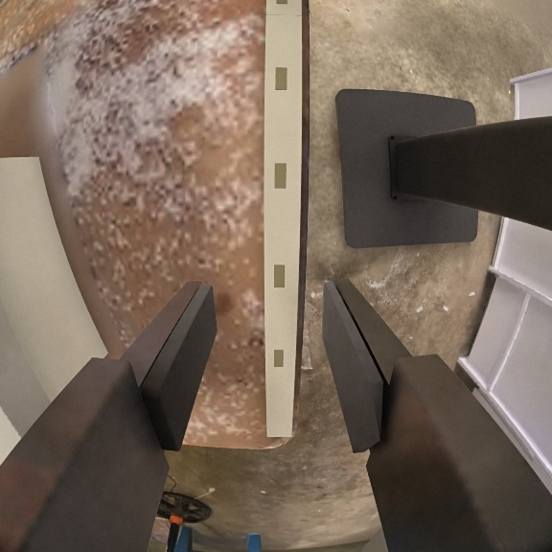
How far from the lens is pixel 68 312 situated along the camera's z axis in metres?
0.110

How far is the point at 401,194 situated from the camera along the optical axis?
0.811 metres

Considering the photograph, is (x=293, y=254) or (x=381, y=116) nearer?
(x=293, y=254)

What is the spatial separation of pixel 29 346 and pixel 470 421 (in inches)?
5.00

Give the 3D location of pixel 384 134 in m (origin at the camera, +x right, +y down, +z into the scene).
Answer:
(0.316, -0.416, 0.766)

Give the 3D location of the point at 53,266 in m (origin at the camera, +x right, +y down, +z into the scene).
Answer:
(-0.098, -0.005, 0.105)

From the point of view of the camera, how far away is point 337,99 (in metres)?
0.735

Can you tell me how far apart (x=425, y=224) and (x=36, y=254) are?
959 mm

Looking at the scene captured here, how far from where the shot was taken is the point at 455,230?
0.856 meters

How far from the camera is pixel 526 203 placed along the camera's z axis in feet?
1.025

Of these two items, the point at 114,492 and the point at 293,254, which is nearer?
the point at 114,492

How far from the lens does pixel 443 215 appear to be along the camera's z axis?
841mm

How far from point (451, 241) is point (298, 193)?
963mm

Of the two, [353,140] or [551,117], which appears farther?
[353,140]

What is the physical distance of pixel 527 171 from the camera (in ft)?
0.974

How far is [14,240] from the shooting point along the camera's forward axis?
3.30 inches

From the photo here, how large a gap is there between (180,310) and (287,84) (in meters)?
0.083
